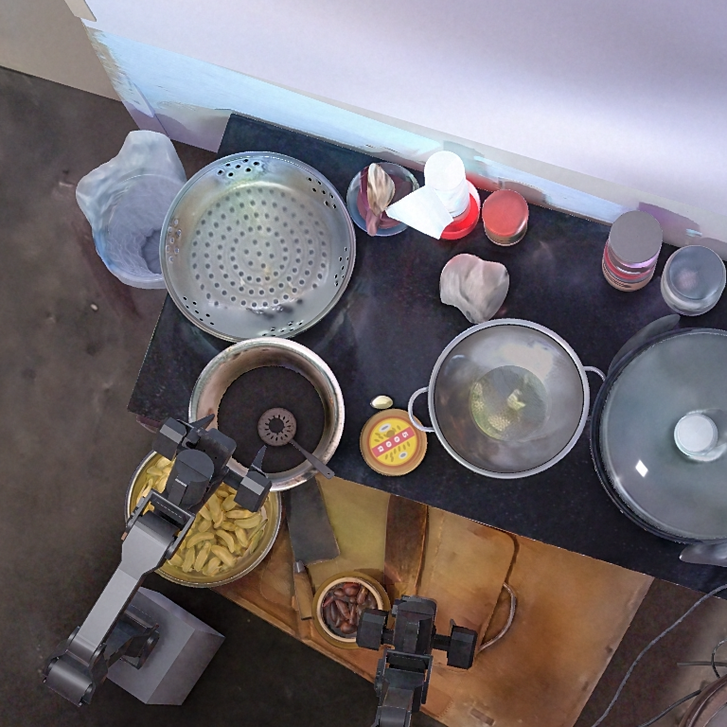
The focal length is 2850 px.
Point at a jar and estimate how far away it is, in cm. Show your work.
Location: (642, 249)
Edge pixels: (609, 235), (659, 249)
Apparent size = √((659 - 609)² + (249 - 235)²) = 52 px
Actual size ≈ 7.8 cm
Distance from the camera = focal length · actual size / apparent size = 2850 · 7.8 / 52 = 427.5 cm
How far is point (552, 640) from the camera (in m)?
4.698
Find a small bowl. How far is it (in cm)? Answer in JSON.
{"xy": [362, 222], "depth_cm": 453.4}
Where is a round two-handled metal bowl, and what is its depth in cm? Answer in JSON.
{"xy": [569, 407], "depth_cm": 447.0}
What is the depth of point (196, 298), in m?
4.546
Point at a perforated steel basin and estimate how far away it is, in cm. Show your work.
Location: (272, 247)
Edge pixels: (159, 252), (355, 240)
Apparent size = √((355 - 159)² + (252 - 240)²) = 196 px
Actual size ≈ 31.3 cm
Distance from the camera = focal length · actual size / apparent size = 2850 · 31.3 / 196 = 455.1 cm
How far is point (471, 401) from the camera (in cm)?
450.2
